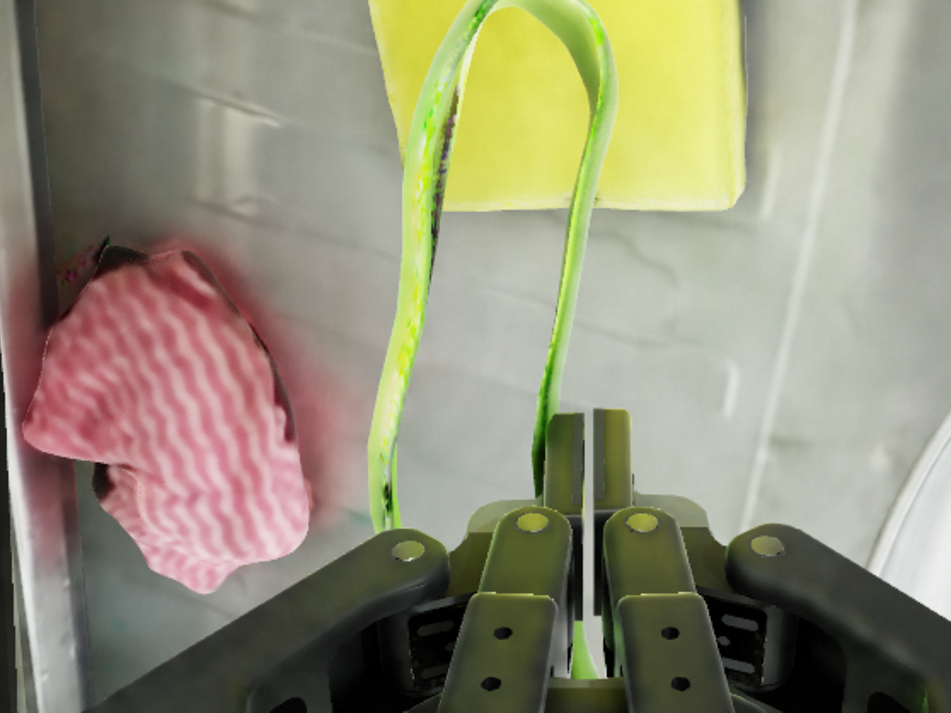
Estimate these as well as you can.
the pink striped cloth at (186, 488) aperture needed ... 9.9 cm
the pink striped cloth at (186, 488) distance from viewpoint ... 31.0 cm
